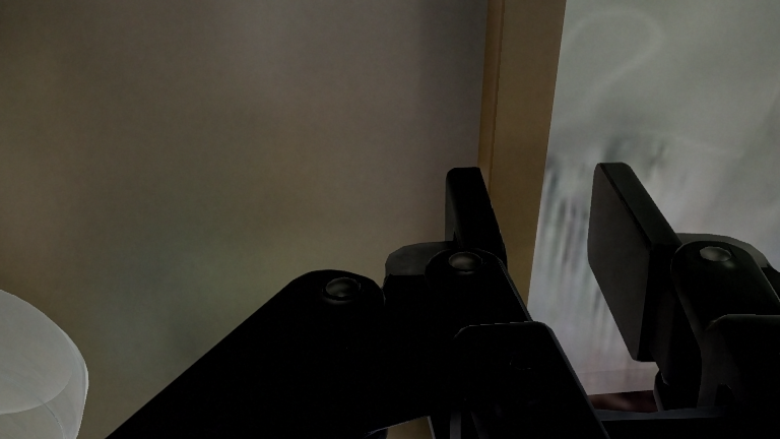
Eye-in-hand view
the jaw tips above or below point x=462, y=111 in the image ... below
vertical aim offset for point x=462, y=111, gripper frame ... up by 1.5 cm
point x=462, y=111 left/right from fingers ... left by 1.3 cm
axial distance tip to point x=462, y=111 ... 1.6 cm
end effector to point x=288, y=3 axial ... 0.9 cm
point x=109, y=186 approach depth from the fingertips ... 1.9 cm
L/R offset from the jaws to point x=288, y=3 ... left by 4.7 cm
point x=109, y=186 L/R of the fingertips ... left
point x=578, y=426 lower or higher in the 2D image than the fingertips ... lower
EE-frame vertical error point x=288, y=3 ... up by 3.8 cm
